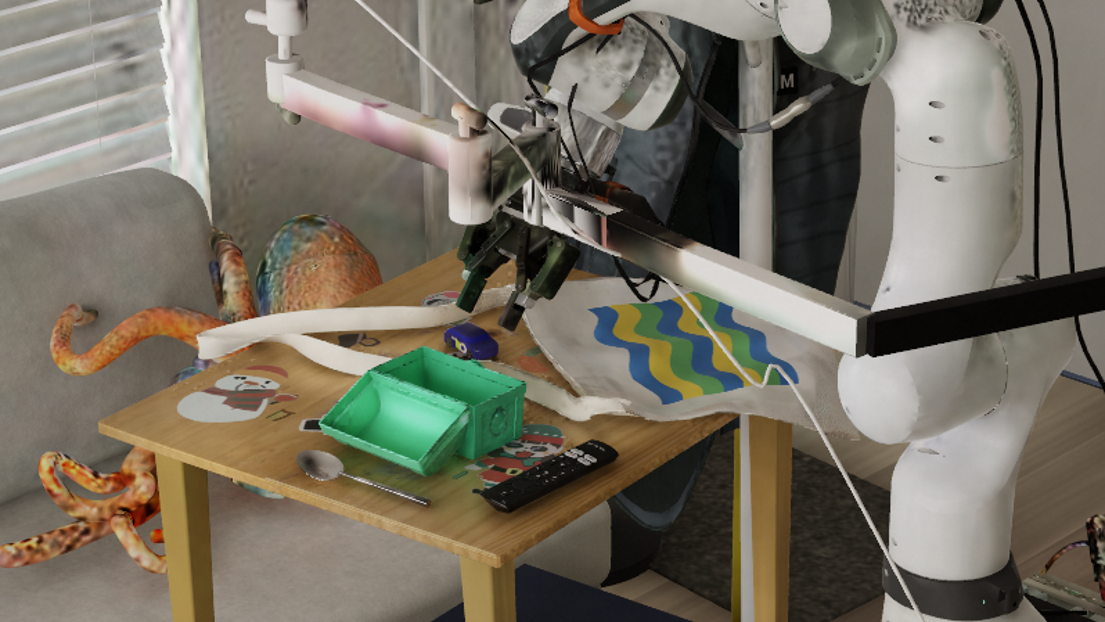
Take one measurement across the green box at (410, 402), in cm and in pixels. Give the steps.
Real size: about 16.1 cm
Opposite edges: (357, 381), (509, 441)
Size in pixels = sqrt((509 - 357)^2 + (441 - 381)^2) = 163 px
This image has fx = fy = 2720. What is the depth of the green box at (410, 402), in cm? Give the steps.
Depth = focal length * real size / size in pixels = 2720 * 16.1 / 163 = 268.7 cm
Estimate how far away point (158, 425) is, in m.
2.67
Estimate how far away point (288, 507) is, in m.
3.65
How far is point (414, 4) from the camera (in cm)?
427.4
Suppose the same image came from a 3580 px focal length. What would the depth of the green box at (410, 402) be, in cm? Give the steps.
Depth = focal length * real size / size in pixels = 3580 * 16.1 / 163 = 353.6 cm
